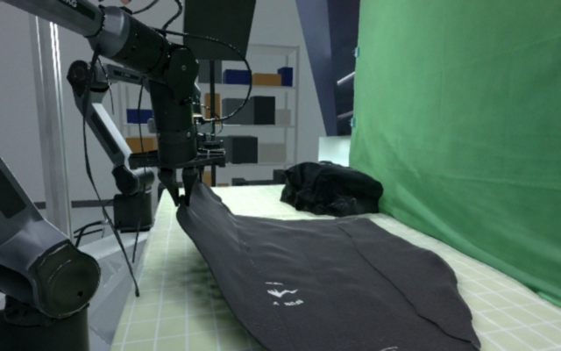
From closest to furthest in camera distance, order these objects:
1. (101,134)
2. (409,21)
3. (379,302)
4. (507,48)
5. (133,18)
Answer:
(133,18) → (379,302) → (507,48) → (101,134) → (409,21)

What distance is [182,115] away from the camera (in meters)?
0.496

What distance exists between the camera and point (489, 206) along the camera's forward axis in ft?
2.402

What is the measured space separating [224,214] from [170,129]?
0.377 meters

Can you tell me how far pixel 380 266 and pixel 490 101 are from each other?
406 millimetres

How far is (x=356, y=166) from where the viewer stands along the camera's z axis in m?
1.286

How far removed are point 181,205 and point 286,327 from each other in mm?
258

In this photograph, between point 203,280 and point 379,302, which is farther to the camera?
point 203,280

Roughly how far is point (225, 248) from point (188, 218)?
0.287 feet

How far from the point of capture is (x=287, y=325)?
455 mm

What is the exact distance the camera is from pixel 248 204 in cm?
119.3

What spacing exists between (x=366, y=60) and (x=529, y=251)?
79.1cm

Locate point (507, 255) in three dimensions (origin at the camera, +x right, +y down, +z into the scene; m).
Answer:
(0.434, 0.154, 0.680)

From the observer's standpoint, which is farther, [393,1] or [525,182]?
[393,1]

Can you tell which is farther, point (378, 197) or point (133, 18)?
point (378, 197)

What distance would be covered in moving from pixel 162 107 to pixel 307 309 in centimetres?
34.9

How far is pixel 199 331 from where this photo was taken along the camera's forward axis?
0.482 m

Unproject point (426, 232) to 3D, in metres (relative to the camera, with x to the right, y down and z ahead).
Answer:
(0.364, 0.141, 0.884)

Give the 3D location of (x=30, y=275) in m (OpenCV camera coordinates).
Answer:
(-0.219, 0.087, 0.310)

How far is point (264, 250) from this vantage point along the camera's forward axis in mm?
712

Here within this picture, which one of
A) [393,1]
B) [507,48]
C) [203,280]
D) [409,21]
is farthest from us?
[393,1]

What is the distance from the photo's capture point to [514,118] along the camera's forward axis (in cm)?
67.5

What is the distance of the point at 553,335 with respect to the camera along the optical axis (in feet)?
1.589
